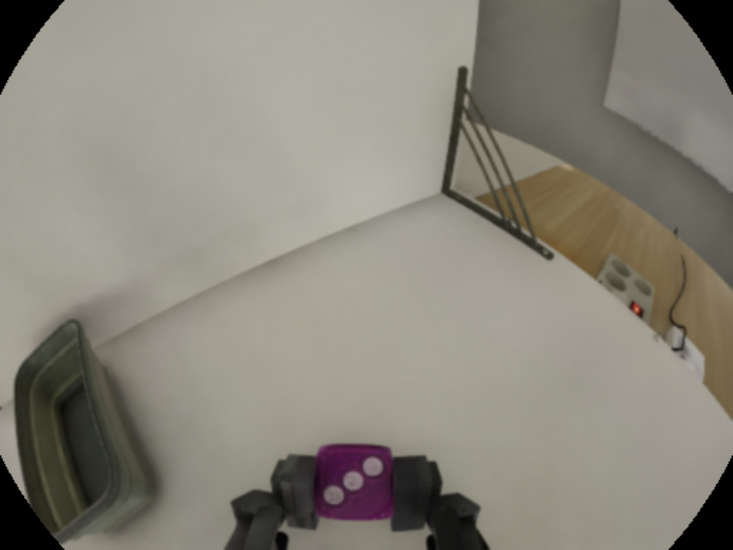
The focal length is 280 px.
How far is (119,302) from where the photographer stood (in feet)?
0.639

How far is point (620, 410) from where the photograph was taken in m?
0.156

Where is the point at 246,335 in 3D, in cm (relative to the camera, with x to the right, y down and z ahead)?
(-10.2, 5.2, 22.1)

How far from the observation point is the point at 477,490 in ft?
0.442

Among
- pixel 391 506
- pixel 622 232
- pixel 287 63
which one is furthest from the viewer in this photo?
pixel 622 232

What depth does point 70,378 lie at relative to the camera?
5.75 inches

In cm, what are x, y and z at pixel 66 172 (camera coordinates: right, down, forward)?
(-21.9, -7.5, 11.0)

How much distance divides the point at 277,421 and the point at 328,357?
64 mm

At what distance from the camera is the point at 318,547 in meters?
0.110

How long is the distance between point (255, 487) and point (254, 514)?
0.250 feet

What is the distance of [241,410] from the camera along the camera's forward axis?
0.174m

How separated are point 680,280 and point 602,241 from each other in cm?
22.7

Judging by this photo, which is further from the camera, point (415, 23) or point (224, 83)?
point (415, 23)

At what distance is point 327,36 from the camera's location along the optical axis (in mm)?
176

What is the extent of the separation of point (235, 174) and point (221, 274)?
0.341ft

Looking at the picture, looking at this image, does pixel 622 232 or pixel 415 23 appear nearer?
pixel 415 23

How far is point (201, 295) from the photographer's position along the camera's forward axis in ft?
0.823
